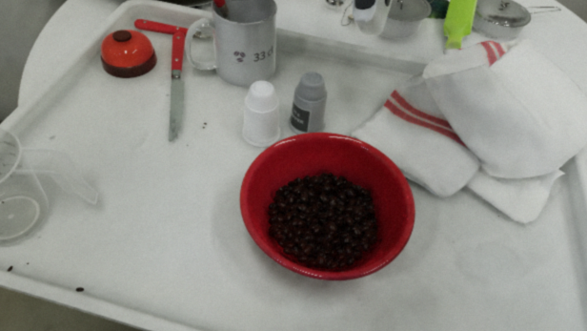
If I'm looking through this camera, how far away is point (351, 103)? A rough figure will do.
Approximately 55 centimeters.
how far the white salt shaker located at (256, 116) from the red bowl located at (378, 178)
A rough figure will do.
Approximately 15 centimeters.
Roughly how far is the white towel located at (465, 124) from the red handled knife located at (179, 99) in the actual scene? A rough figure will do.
Approximately 34 centimeters.
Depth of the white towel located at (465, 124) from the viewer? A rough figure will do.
Approximately 47 centimeters.
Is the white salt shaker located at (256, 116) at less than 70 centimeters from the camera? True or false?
True.
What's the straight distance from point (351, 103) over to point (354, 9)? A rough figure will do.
Approximately 17 centimeters.
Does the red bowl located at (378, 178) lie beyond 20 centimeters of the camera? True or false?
True.
